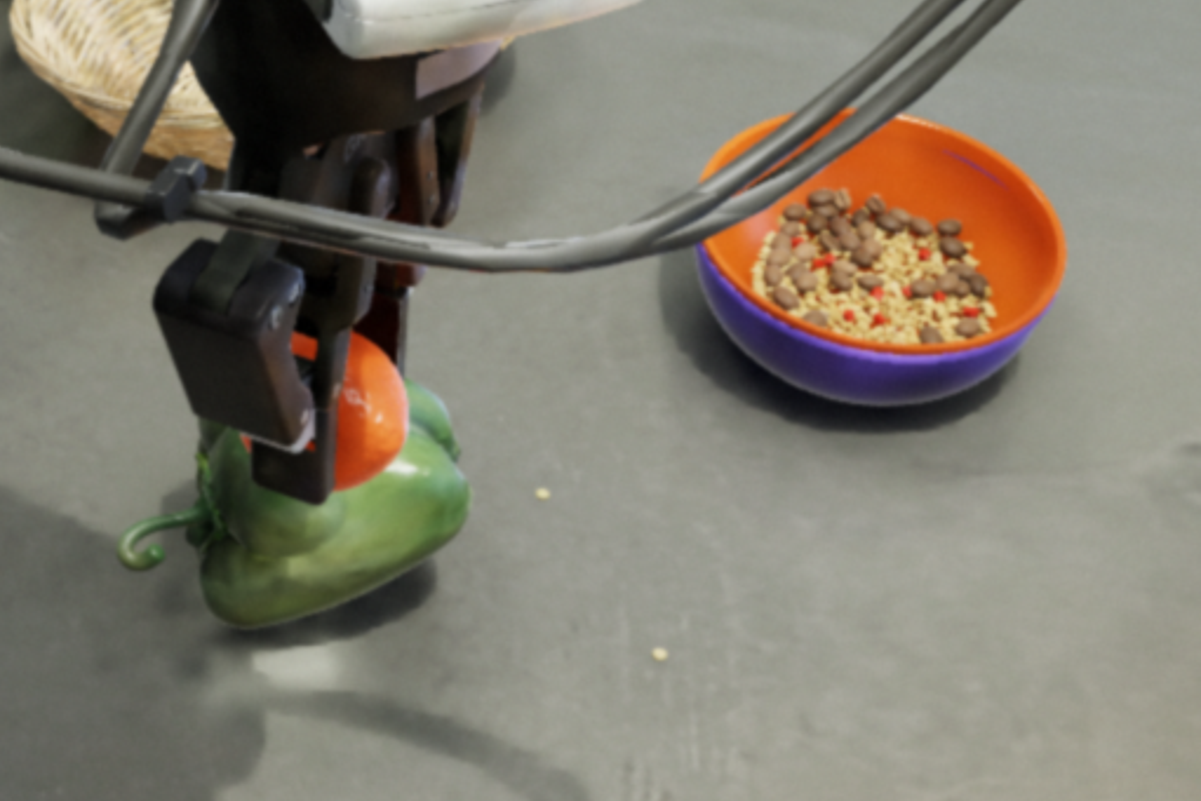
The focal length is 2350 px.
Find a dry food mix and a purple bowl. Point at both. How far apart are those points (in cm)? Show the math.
Dry food mix: pixel (790, 250), depth ~ 90.1 cm
Purple bowl: pixel (795, 346), depth ~ 82.6 cm
Gap across the image ~ 4.0 cm
Depth gap = 90.1 - 82.6 = 7.5 cm
Straight-line distance = sqrt(gap across the image**2 + depth gap**2) = sqrt(4.0**2 + 7.5**2) = 8.5 cm
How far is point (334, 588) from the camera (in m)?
0.738
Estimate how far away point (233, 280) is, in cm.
51.5
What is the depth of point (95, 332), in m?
0.863
